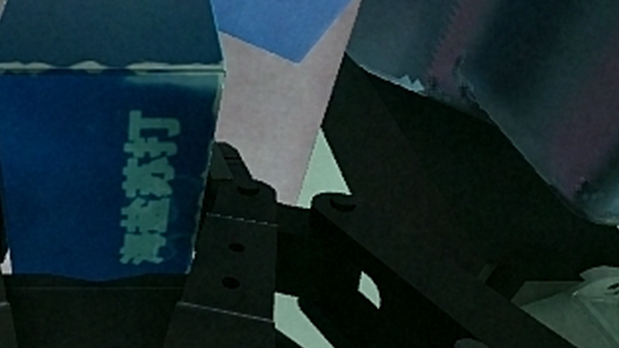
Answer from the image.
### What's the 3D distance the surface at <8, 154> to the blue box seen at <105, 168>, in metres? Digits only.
0.020

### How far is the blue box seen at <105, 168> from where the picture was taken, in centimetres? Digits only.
10.5

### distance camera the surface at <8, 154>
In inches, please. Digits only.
3.8

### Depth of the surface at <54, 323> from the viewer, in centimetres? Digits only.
7.1

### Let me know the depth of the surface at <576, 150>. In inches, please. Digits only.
16.7

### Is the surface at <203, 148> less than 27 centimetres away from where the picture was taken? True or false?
True.

